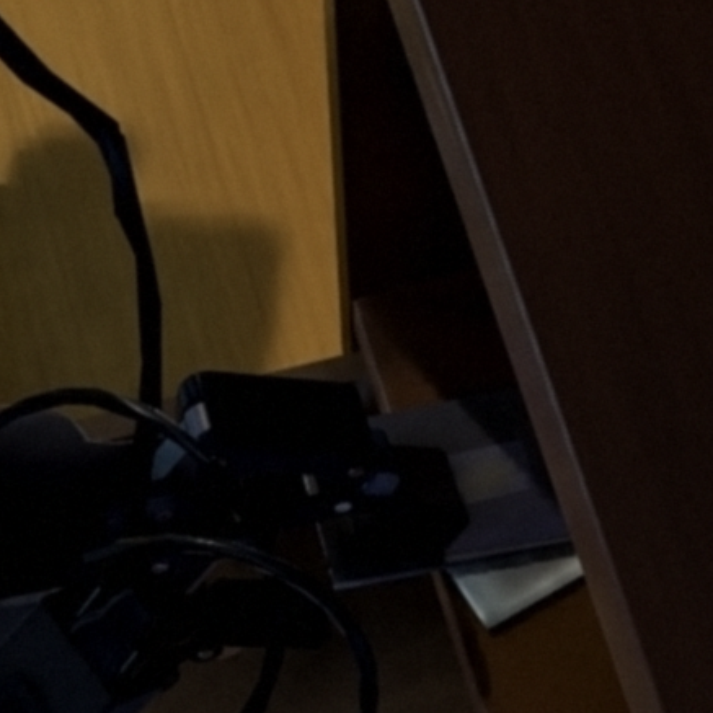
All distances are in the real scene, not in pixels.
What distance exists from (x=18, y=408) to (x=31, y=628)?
0.073 m

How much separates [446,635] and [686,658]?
0.555 m

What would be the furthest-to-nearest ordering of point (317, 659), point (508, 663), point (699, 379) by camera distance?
point (317, 659) → point (508, 663) → point (699, 379)

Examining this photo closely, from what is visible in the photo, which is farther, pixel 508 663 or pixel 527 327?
pixel 508 663

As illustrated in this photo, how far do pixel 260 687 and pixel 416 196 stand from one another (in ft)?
0.650

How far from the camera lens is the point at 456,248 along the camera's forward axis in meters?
1.181

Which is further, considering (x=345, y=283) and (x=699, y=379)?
(x=345, y=283)

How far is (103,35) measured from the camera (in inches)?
102.01

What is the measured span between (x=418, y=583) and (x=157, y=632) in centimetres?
15.1

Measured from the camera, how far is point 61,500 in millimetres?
1068

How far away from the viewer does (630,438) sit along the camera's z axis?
727 mm

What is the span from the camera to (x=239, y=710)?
4.080ft

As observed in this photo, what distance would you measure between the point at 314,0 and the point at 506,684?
152.0cm

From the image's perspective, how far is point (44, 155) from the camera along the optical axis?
8.342 feet

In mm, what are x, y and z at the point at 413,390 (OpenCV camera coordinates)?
(18, 11, 1172)

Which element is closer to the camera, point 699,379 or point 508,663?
point 699,379

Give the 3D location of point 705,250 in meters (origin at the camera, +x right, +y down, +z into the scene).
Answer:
(0.069, -0.021, 0.748)

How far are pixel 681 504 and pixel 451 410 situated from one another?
441 mm

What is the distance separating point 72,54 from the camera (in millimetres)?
2584

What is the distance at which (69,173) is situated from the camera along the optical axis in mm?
2535

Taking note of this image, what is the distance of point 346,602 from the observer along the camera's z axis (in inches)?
49.72

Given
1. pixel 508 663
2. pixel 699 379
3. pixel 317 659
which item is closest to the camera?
pixel 699 379

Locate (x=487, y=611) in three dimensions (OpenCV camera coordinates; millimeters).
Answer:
(39, 76, 1130)
